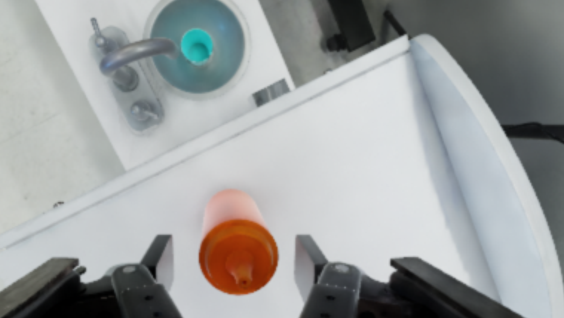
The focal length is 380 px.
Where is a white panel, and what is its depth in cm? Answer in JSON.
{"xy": [517, 214], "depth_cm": 21.1}
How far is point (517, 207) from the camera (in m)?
0.208
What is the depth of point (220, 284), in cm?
16.2
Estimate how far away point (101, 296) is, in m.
0.120
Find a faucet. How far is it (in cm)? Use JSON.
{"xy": [112, 61], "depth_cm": 44.0}
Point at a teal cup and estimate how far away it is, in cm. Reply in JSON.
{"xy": [202, 40], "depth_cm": 62.7}
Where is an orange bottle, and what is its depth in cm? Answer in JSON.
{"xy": [238, 219], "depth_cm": 16.6}
